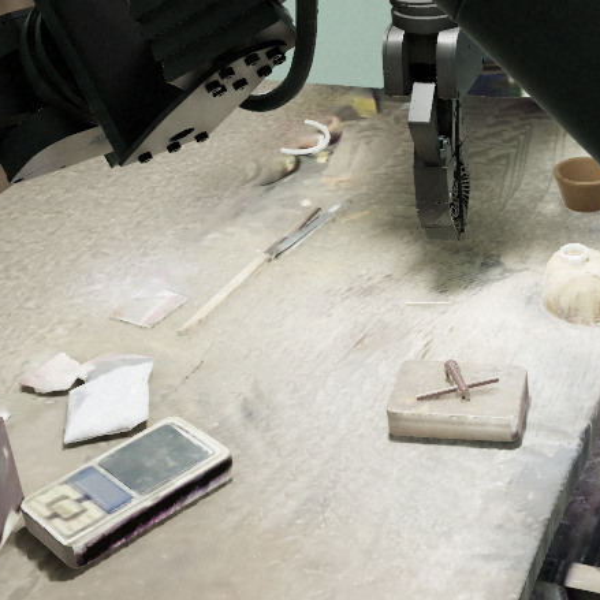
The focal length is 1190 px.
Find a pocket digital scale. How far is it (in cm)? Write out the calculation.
Location: (105, 488)
Endpoints: (40, 541), (211, 438)
Span in pixels = √((211 - 40)² + (541 - 438)²) = 200 px
Physical span ≈ 11.9 cm
Distance from the camera = focal length × physical span / span in pixels = 1190 × 11.9 / 200 = 70.8 cm
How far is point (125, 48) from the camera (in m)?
0.45
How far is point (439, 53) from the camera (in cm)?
80.3
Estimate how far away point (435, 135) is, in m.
0.84
